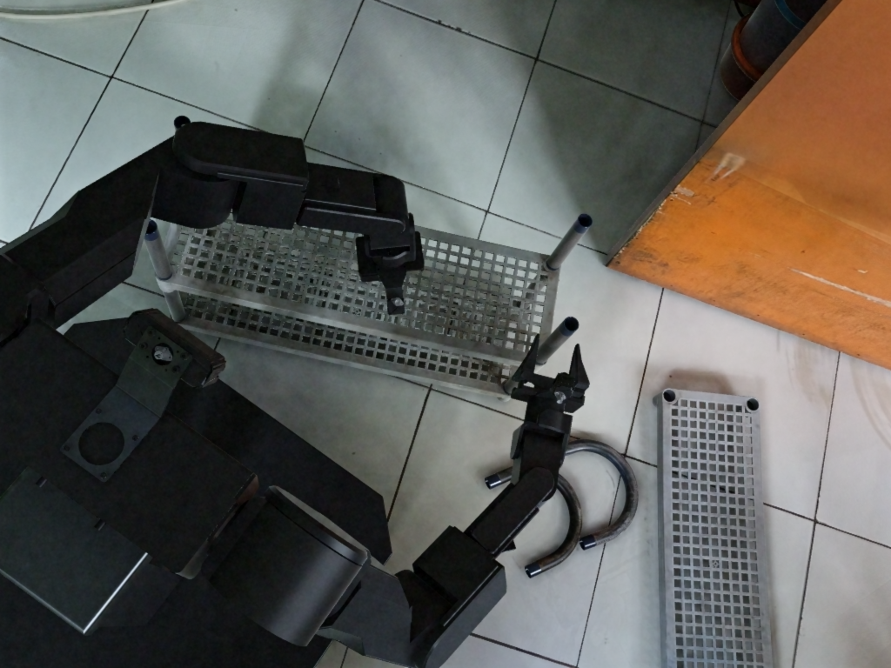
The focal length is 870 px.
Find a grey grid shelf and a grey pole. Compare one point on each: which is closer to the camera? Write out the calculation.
Grey grid shelf: pixel (666, 608), depth: about 157.3 cm
Grey pole: pixel (559, 332), depth: about 131.2 cm
Compare the depths: 131.2 < 157.3
Answer: grey pole
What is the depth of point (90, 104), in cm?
173.0
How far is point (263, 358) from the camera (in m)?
1.63
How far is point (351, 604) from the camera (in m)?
0.91
